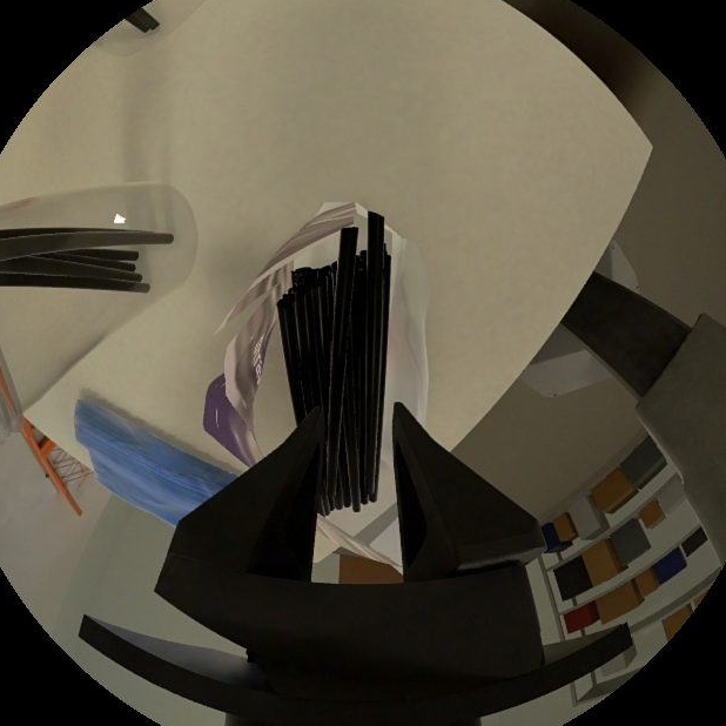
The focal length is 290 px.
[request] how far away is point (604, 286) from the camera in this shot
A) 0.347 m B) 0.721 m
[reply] A) 0.347 m
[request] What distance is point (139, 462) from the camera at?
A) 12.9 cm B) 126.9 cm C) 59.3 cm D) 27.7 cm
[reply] D) 27.7 cm
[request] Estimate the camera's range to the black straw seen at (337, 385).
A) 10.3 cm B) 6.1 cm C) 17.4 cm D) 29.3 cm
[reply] C) 17.4 cm
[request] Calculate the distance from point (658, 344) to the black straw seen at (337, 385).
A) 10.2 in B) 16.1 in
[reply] B) 16.1 in
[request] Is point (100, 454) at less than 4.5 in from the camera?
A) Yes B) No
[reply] B) No
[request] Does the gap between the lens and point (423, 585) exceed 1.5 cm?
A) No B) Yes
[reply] B) Yes
